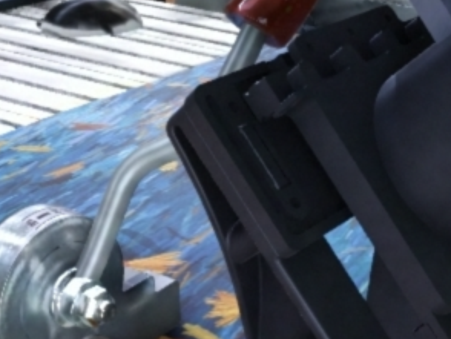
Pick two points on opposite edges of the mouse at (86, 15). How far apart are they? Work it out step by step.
Actual size ≈ 9.7 cm
Endpoints: (44, 15), (141, 15)
Apparent size = 141 - 44 = 97 px
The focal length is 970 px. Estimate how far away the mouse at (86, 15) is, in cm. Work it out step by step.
Distance from the camera = focal length · actual size / apparent size = 970 · 9.7 / 97 = 97.0 cm
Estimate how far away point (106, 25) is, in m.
0.985
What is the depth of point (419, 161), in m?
0.252
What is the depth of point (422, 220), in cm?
26.1
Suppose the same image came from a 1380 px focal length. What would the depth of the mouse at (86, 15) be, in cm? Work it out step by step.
Distance from the camera = focal length · actual size / apparent size = 1380 · 9.7 / 97 = 138.0 cm
